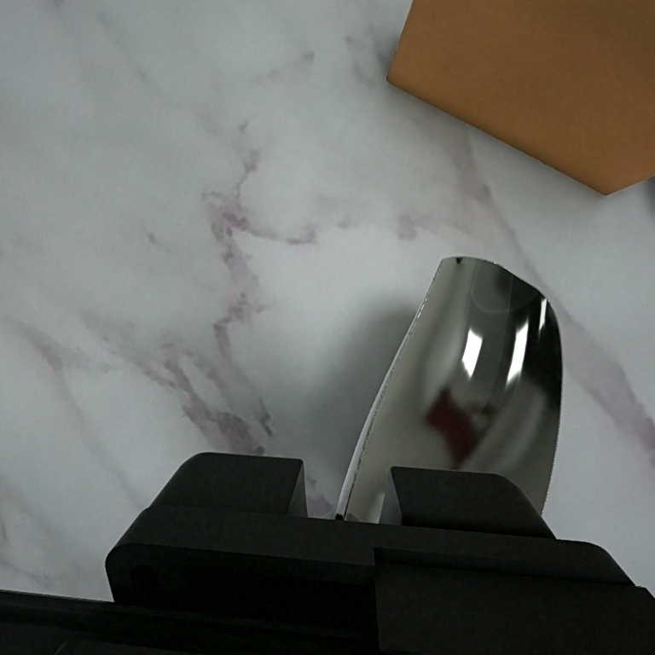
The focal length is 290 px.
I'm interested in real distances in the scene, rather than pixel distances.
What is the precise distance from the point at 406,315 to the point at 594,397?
0.15 meters

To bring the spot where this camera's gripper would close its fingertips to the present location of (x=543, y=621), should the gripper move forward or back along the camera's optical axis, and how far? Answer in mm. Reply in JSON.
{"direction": "back", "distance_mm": 111}

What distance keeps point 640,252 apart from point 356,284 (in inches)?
8.18

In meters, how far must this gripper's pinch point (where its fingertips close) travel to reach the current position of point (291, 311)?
0.12

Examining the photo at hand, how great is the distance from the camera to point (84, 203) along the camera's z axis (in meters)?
0.17

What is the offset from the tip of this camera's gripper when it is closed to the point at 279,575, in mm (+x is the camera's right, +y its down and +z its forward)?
(-11, -65, -106)

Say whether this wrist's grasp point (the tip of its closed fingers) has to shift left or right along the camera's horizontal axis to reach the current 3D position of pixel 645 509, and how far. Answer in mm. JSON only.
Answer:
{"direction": "right", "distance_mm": 229}

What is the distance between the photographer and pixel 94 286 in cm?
17.5

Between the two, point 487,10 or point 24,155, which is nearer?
point 487,10

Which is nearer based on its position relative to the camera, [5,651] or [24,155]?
[5,651]

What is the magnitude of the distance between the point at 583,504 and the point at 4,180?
1.422ft

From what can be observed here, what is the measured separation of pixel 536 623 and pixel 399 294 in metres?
0.17

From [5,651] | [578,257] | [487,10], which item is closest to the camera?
[5,651]

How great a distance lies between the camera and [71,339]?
17.4cm

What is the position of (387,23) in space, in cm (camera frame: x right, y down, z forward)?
(3.9, -19.6, 18.6)

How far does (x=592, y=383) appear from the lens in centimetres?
20.6

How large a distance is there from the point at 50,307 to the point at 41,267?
0.080 feet

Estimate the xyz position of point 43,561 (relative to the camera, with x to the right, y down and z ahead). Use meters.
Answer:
(-0.175, 0.144, 0.177)

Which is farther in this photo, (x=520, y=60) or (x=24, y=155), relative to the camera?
(x=24, y=155)

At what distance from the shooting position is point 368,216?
7.42 inches

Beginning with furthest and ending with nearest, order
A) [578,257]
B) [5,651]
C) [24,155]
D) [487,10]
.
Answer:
[578,257]
[24,155]
[487,10]
[5,651]

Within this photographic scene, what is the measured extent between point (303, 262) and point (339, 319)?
0.04m

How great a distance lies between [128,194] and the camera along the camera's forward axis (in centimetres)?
17.5

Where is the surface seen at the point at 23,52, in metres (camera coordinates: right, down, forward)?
(-0.177, -0.160, 0.168)

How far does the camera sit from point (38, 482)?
0.575ft

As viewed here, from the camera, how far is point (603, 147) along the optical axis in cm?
17.1

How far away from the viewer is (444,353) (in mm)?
138
